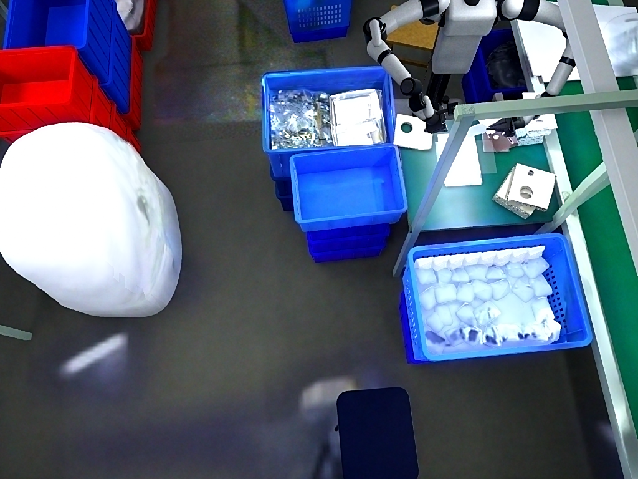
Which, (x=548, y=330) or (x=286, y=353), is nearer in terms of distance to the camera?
(x=548, y=330)

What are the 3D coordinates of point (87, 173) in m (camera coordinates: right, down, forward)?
(-0.996, -0.283, 2.192)

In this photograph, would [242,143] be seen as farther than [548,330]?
Yes

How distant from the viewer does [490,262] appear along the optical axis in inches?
84.89

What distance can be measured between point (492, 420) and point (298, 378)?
1.032 m

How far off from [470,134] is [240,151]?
154.7 centimetres

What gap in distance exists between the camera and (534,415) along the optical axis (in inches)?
104.10

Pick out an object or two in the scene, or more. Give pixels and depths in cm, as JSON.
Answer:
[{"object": "blue crate", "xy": [346, 5], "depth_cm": 315.0}, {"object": "empty blue bin", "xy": [377, 171], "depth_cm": 243.1}, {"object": "beige holed card", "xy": [416, 138], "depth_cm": 231.8}, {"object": "flat rectangular sheet", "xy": [471, 178], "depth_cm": 224.3}, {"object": "blue slotted basket", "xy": [564, 280], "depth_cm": 206.9}]

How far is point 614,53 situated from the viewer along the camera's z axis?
2.412 metres

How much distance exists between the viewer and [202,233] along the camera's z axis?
9.929ft

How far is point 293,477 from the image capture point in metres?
2.585

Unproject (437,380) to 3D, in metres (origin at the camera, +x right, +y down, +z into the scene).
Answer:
(0.633, 0.752, 2.714)

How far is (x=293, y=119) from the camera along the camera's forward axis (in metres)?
2.484

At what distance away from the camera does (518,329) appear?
2082 millimetres

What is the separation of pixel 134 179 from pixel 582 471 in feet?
8.645

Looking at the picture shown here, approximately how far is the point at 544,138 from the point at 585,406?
141.8 cm

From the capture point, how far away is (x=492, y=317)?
2085 millimetres

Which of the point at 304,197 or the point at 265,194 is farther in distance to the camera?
the point at 265,194
